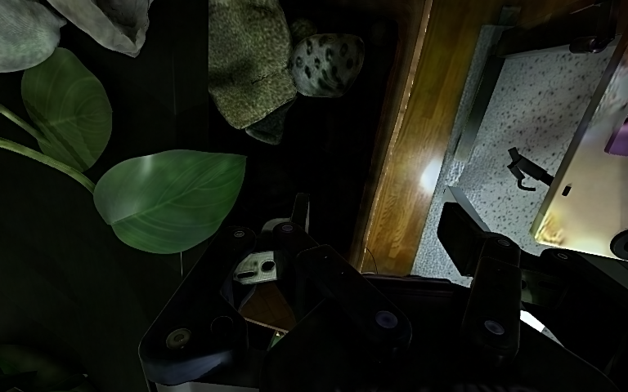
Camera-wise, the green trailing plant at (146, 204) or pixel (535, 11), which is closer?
green trailing plant at (146, 204)
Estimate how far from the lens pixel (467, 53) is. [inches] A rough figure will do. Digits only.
53
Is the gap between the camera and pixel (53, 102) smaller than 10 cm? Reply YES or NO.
NO
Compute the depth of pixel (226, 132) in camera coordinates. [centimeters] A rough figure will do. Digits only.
37
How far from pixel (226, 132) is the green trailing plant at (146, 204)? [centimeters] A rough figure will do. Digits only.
21
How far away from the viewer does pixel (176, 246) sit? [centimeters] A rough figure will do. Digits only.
21
